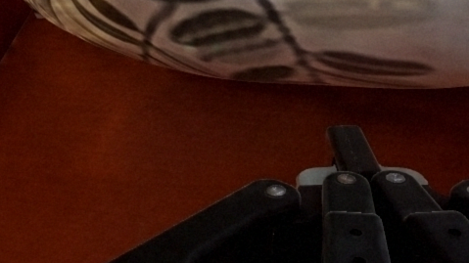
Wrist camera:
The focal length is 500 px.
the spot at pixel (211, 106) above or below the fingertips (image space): above
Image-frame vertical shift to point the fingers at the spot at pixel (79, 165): down
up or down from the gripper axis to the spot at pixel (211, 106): down
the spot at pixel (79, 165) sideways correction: left: 5.1in
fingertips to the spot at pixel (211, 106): 5.2in
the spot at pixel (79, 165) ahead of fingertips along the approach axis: 3.7in
